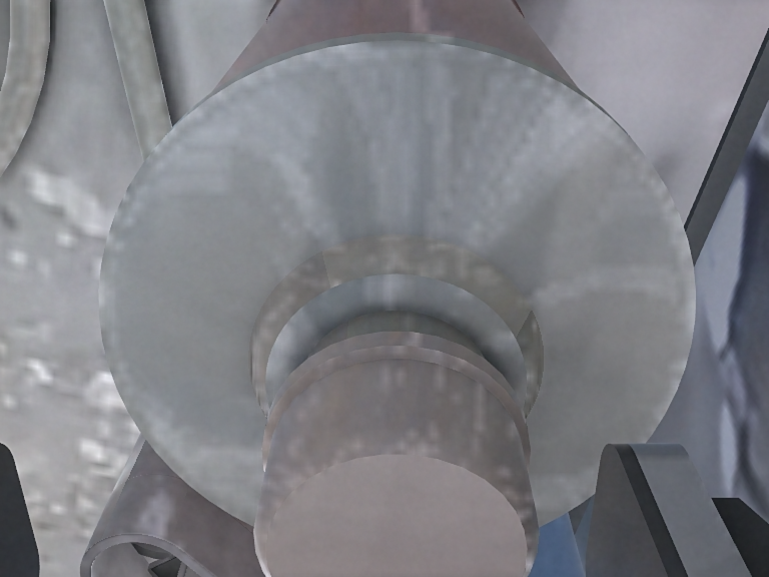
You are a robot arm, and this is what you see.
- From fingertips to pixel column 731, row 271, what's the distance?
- 19.9cm
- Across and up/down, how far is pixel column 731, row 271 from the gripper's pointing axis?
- 11.2cm right and 5.0cm down
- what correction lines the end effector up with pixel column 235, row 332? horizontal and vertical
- 1.2cm left and 0.5cm up
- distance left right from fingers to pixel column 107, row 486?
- 10.0cm left
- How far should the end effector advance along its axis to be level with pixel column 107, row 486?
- 18.5cm
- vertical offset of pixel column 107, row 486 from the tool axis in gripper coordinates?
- 15.8cm down
